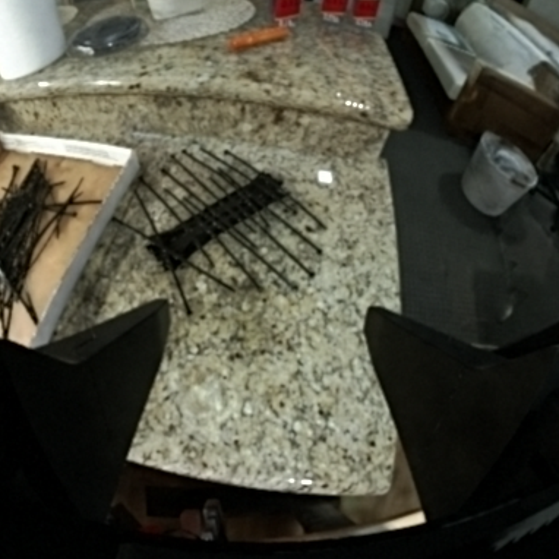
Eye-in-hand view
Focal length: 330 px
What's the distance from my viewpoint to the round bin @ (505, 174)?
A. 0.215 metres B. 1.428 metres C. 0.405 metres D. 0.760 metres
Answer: B
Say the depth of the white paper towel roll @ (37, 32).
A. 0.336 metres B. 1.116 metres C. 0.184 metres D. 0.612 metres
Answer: A
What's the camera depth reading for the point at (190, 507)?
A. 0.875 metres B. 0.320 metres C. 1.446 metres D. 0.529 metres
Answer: A
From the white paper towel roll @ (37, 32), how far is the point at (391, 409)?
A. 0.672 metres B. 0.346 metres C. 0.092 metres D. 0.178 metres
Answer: A
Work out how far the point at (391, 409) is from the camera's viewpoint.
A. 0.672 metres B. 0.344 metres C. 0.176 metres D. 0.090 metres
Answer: D
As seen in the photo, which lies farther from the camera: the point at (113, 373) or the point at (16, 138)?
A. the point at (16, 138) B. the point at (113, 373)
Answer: A
